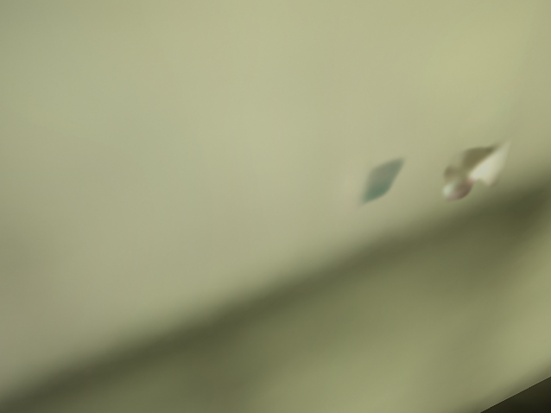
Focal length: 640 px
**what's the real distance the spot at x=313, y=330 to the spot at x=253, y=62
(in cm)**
About 43.0 cm, straight-line.

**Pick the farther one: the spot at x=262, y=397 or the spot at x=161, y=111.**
The farther one is the spot at x=262, y=397.

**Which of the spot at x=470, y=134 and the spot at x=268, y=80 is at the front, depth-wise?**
The spot at x=268, y=80 is in front.

